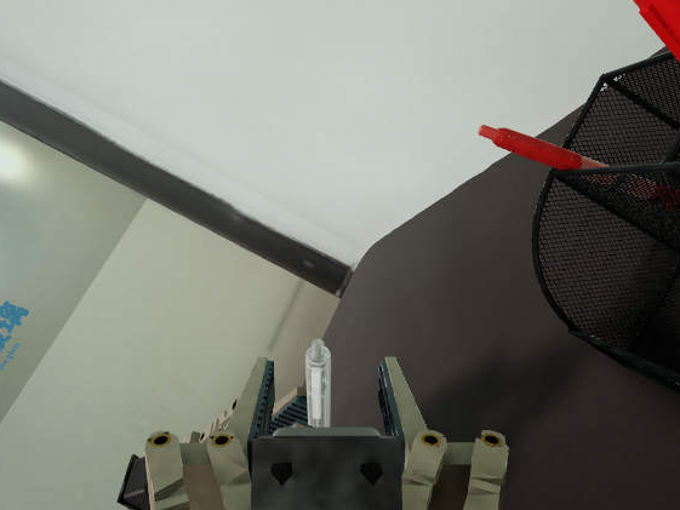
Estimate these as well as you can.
In three-dimensional space, how far apart are the point at (636, 465) and the point at (676, 490)? (in mm) Answer: 23 mm
Give the 3D distance separating the red retractable pen at (548, 150) and the translucent pen at (315, 387). (in mm) Answer: It's about 166 mm.
From the camera's point of view, is the point at (235, 223) or the translucent pen at (315, 387) farther away? Answer: The point at (235, 223) is deeper.
How far off is the point at (636, 465) from whoever took this picture? (in mm) Answer: Estimated at 254 mm.
What is the depth value of the red retractable pen at (548, 150)? (in mm) Answer: The camera is 248 mm from the red retractable pen at (548, 150).
Depth of the point at (674, 281) minus depth of the point at (676, 490)? (in mm) Answer: Roughly 51 mm farther from the camera.
